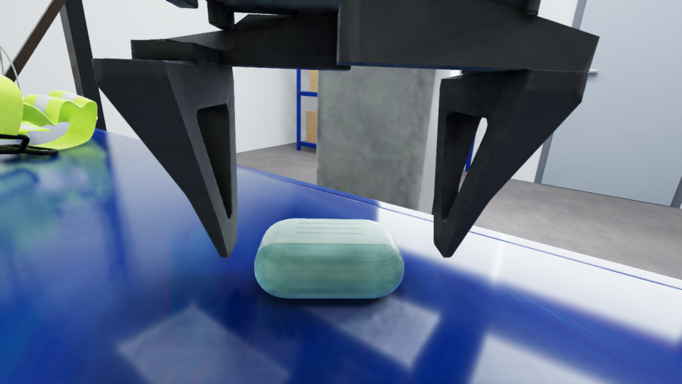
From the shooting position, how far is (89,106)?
1.203 ft

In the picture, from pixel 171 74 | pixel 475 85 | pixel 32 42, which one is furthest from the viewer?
pixel 32 42

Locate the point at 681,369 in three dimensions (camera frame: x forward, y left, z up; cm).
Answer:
(10.2, -10.7, -5.6)

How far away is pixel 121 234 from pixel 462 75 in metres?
0.184

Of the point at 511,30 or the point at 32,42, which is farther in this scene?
the point at 32,42

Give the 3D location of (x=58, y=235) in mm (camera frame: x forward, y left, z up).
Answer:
(168, 146, -23)

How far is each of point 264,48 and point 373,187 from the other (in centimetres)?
32.1

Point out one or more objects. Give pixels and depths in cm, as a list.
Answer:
- neon green reflective vest (50, 111): 30.7 cm
- pale green earbud case (294, 260): 11.9 cm

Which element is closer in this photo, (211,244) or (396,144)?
(211,244)

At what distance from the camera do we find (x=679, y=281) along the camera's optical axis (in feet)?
0.493

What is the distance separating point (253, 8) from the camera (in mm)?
129

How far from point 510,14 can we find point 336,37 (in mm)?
63

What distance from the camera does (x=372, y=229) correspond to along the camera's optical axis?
14.3cm

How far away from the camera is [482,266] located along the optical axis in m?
0.156

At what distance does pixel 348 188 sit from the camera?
18.10 inches

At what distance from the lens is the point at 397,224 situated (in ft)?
0.649

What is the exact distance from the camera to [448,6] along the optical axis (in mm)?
84

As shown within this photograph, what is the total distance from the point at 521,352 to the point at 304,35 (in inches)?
5.35
